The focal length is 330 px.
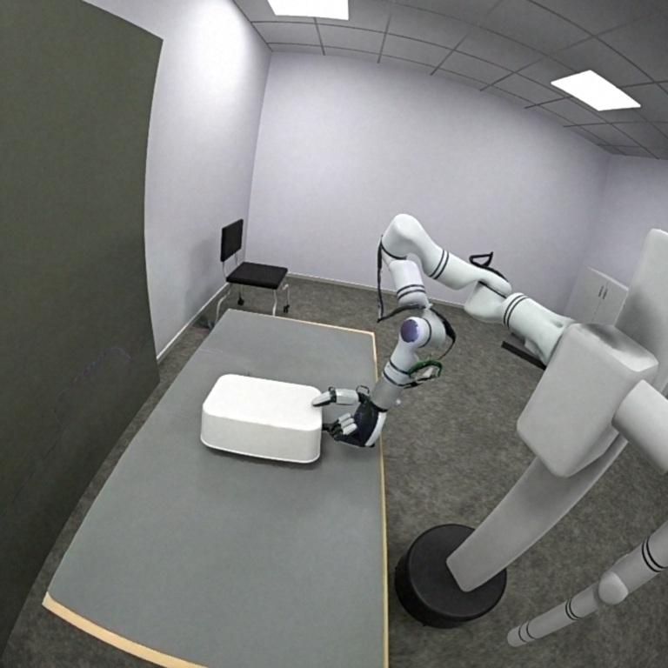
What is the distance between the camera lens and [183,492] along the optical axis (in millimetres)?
571

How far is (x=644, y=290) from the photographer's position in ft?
1.437

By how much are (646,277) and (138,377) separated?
7.021ft

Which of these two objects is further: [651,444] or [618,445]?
[618,445]

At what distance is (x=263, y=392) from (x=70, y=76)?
4.114 feet

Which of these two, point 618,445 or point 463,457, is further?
point 463,457

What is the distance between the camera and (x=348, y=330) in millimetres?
1310

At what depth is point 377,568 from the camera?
0.500 metres

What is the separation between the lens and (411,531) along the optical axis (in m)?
1.322

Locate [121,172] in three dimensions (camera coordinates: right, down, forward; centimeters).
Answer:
(-93.6, -71.0, 111.6)

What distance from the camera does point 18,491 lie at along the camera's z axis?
69.5 cm

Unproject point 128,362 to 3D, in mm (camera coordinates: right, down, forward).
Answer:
(-1094, 150, 1511)

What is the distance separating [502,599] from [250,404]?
4.651 ft

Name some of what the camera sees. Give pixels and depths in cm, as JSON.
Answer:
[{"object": "white box", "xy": [245, 422], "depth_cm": 63.8}, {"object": "office chair", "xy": [268, 277], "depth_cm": 250.6}]

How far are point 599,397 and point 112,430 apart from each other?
6.239 ft

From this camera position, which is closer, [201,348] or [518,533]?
[518,533]

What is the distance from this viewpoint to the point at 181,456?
0.650 m

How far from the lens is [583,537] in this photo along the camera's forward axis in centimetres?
124.7
